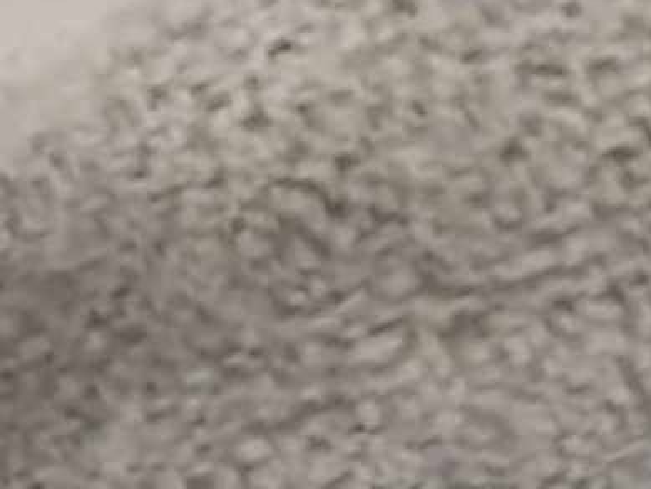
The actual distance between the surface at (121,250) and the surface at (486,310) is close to 28 mm.
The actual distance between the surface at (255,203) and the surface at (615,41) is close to 29 mm.
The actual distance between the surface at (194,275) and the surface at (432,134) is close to 21 mm.
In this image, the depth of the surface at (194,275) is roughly 135 mm.
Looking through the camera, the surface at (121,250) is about 136 mm away.
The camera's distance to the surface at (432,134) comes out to 132 mm.
